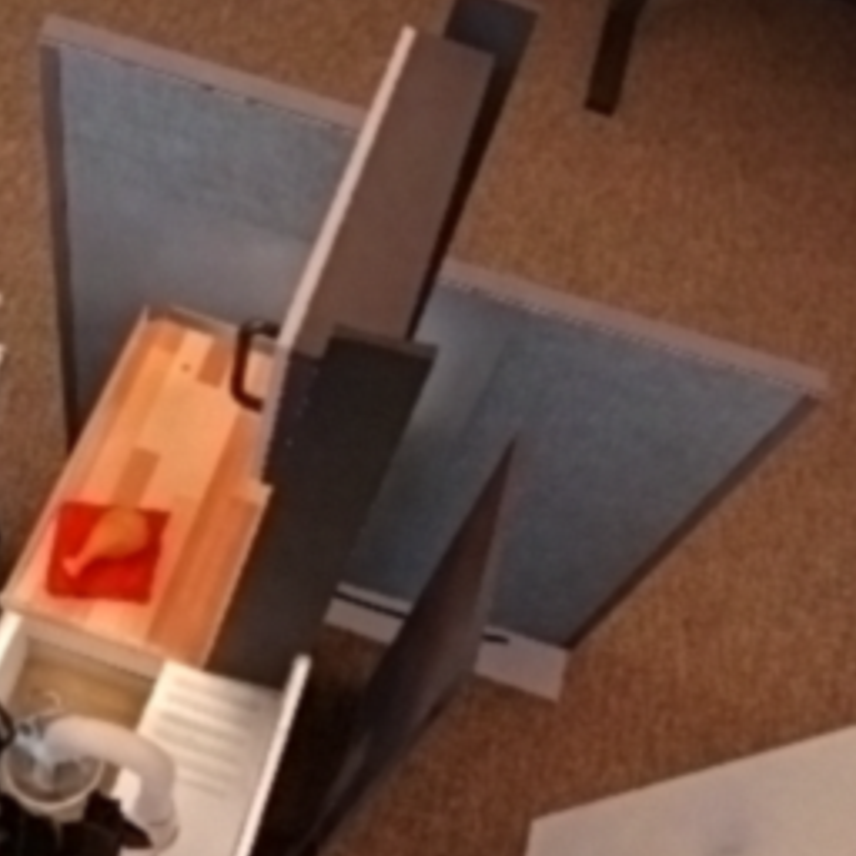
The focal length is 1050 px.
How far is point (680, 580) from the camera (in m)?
1.806
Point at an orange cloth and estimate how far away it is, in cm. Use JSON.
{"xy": [91, 576], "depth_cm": 104.1}
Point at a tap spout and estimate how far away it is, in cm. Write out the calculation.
Position in the image: (152, 794)
Opposite edges: (57, 722), (173, 795)
Size in the image = √((173 − 57)² + (795 − 722)²) = 137 px
Real size ≈ 10.8 cm
Distance = focal length × real size / size in the image = 1050 × 10.8 / 137 = 82.8 cm
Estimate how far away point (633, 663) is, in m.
1.714
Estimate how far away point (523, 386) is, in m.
1.193
